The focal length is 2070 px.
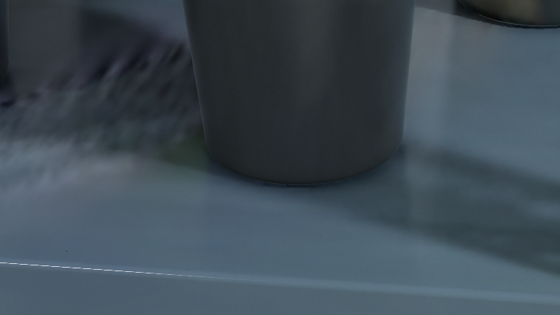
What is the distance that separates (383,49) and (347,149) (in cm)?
3.5

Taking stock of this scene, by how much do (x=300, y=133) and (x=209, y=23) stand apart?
1.74 inches

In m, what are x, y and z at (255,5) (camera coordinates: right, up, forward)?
(-0.007, 0.045, 0.618)

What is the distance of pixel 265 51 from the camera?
24.65 inches

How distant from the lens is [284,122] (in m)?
0.639

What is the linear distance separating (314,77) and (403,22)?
1.36 inches

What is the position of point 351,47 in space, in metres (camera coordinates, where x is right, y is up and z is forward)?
(0.022, 0.034, 0.627)

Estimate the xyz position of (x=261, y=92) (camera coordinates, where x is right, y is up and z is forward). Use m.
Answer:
(-0.006, 0.020, 0.635)

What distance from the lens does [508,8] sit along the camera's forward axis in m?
0.748

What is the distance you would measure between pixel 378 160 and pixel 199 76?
2.47 inches

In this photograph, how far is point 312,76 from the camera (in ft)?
2.064

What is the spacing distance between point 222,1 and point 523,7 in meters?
0.161

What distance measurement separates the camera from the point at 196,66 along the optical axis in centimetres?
65.4

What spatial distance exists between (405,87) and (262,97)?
0.168 ft

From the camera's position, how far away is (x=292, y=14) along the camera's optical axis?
617mm

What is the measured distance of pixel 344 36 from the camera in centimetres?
62.4

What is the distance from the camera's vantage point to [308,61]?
24.66 inches

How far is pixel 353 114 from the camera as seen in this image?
64.1 centimetres
